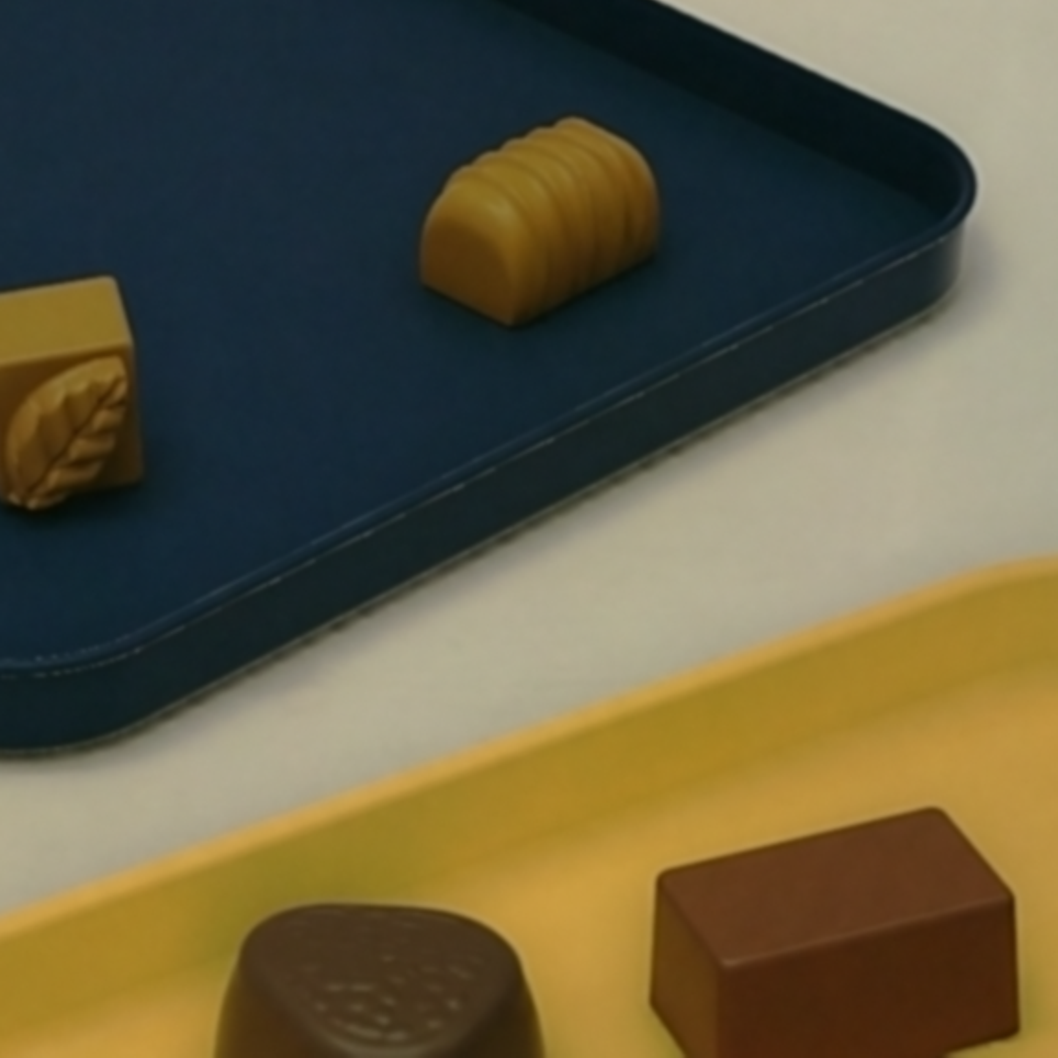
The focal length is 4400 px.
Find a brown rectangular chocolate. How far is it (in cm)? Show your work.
Position in the image: (816, 921)
Edges: (652, 942), (1017, 928)
Size in pixels = sqrt((1017 - 652)^2 + (942 - 928)^2) = 365 px
True size: about 3.8 cm
Distance = focal length * true size / size in pixels = 4400 * 3.8 / 365 = 45.8 cm
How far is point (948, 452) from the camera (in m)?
0.575
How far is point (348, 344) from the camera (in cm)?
60.0
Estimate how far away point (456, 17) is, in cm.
68.4
